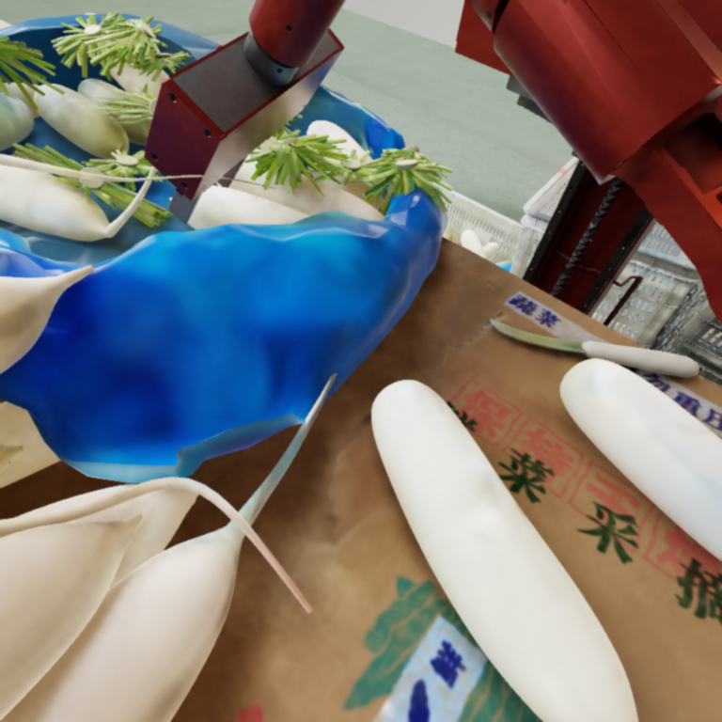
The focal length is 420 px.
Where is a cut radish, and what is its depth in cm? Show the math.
Location: (146, 46)
Edge pixels: (90, 61), (161, 31)
Apparent span = √((161 - 90)² + (61 - 31)²) = 77 px
Real span ≈ 9.9 cm
Depth = focal length × real span / apparent span = 420 × 9.9 / 77 = 54.0 cm
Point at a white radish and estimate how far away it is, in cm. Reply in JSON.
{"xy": [539, 653], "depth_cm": 19.7}
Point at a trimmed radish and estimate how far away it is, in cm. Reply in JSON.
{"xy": [127, 493], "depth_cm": 19.0}
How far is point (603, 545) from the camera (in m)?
0.291
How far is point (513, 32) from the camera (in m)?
0.194
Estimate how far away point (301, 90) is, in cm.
33.4
